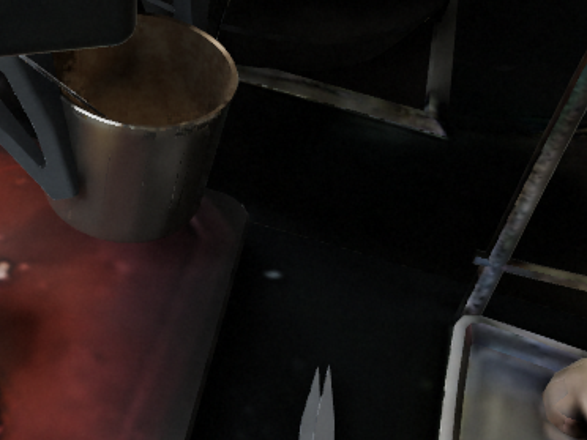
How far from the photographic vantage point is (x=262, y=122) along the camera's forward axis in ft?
2.197

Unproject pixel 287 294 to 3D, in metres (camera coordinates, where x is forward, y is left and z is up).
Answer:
(0.580, 0.003, -0.034)

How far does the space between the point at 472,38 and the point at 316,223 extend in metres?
0.219

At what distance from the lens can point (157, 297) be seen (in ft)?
1.746

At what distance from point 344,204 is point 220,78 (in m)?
0.144

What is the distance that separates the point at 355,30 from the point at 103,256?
221 mm

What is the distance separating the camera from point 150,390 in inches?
19.49

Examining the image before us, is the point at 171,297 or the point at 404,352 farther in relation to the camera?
the point at 404,352

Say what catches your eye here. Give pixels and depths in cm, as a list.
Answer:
- rack (497, 420): 55.2 cm

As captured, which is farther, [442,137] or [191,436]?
[442,137]

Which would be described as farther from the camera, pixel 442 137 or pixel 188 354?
pixel 442 137

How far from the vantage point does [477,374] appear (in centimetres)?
56.9

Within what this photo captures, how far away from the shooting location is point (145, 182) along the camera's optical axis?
485mm

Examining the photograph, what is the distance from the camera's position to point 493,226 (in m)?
0.652

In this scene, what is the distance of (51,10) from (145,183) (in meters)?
0.305

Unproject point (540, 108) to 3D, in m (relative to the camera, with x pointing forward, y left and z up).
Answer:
(0.742, -0.141, 0.064)

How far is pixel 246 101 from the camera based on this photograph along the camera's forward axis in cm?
68.0

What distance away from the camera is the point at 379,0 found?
729mm
